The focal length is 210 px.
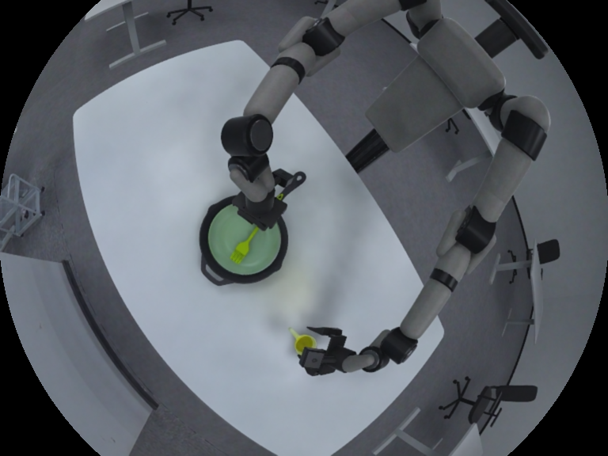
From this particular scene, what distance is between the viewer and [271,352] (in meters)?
0.479

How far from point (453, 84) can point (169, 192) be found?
2.391ft

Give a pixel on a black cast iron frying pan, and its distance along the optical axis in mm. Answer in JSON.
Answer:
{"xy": [227, 275], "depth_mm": 469}

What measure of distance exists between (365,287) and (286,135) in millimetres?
532

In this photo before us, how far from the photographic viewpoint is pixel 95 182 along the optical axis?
0.391 meters

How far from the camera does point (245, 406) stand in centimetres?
41.7

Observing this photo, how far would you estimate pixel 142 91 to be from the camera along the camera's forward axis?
48.0 cm

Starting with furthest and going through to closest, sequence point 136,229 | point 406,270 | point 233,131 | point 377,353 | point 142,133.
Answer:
point 406,270 → point 142,133 → point 136,229 → point 377,353 → point 233,131

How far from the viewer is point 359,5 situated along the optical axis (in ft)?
0.750

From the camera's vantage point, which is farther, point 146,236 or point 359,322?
point 359,322

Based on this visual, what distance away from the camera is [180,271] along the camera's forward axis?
449 mm

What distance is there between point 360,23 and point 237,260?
600mm

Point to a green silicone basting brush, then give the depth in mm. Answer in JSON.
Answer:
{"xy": [244, 251], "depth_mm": 494}

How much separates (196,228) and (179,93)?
1.607 ft

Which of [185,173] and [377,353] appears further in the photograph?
[185,173]

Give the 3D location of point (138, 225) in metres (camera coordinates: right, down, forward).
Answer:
(-0.428, -0.007, 0.430)

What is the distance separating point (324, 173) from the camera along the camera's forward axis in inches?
25.05

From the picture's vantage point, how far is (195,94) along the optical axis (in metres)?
0.546

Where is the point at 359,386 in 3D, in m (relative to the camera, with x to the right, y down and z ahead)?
(0.181, 0.515, 0.532)
